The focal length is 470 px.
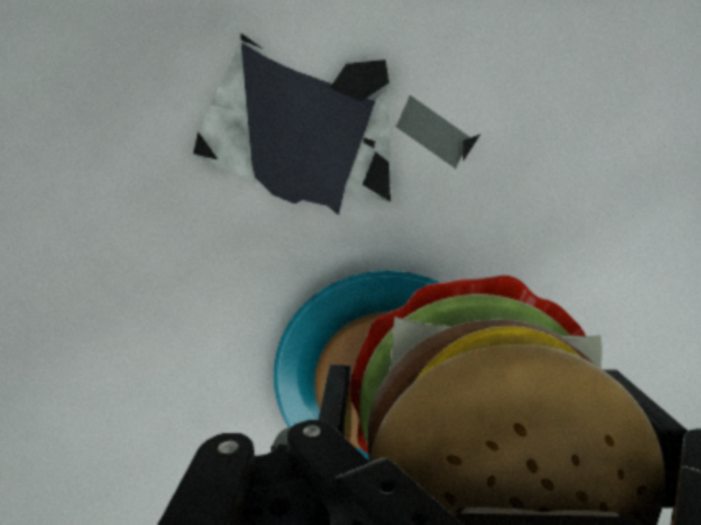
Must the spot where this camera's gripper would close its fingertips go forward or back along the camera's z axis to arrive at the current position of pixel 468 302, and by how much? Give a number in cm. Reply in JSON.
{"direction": "back", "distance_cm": 3.0}

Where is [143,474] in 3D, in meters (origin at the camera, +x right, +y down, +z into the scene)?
(-0.103, 0.106, 0.235)

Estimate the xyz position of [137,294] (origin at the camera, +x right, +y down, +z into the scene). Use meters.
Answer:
(-0.096, 0.015, 0.214)

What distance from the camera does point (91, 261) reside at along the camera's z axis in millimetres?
212

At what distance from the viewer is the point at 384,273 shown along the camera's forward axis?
0.193 m

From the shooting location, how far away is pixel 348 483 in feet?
0.282

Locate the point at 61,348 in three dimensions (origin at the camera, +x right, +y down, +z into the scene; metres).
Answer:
(-0.136, 0.041, 0.222)

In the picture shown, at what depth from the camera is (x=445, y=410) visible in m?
0.097

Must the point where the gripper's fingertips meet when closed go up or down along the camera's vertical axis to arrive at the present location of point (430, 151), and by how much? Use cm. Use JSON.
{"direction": "up", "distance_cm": 8.7}

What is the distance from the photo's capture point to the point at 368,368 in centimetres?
13.9

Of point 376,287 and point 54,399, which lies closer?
point 376,287

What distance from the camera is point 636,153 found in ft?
0.610

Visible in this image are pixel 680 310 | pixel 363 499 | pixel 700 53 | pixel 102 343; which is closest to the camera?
pixel 363 499

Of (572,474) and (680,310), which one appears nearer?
(572,474)

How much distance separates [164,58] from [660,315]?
233 mm

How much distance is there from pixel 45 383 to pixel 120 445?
47 millimetres

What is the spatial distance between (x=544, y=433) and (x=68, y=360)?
0.709 ft

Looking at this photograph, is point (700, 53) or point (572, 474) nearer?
point (572, 474)

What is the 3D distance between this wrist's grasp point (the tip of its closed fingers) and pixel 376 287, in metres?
0.054

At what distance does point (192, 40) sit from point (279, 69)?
0.121 feet

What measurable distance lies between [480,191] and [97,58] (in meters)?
0.165

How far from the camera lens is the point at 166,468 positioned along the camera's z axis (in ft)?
0.764

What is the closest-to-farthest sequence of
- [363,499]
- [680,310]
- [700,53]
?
[363,499] → [700,53] → [680,310]

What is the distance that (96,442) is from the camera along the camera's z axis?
0.232 metres

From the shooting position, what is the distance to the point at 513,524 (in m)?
0.085

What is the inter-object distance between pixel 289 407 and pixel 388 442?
11.6 centimetres

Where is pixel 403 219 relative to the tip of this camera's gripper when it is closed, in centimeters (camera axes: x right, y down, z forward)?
(-1.8, -6.0, 3.5)
